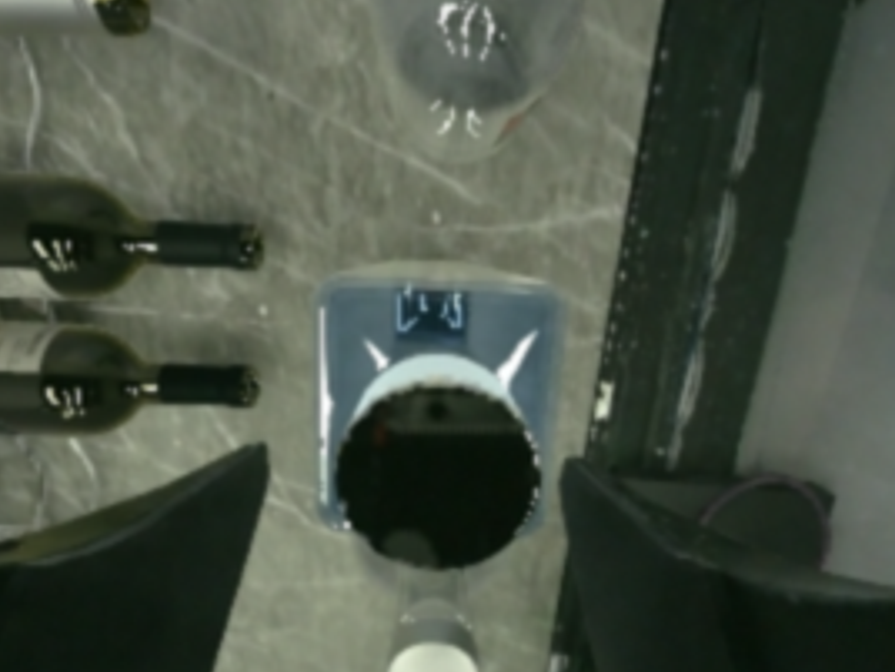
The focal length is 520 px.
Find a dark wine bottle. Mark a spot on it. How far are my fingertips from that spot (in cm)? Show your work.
Where the fingertips would meet: pixel (410, 447), depth ≈ 14.5 cm
Dark wine bottle: pixel (41, 252), depth ≈ 29.3 cm
Ahead = object depth - fingertip depth = 29.3 - 14.5 = 14.8 cm
Right of the fingertips ≈ -21.5 cm
Down from the fingertips ≈ -9.4 cm
Total distance = sqrt(ahead^2 + right^2 + down^2) = sqrt(14.8^2 + (-21.5)^2 + (-9.4)^2) = 27.7 cm
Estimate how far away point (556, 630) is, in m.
0.460
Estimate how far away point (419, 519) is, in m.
0.086
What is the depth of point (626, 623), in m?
0.104
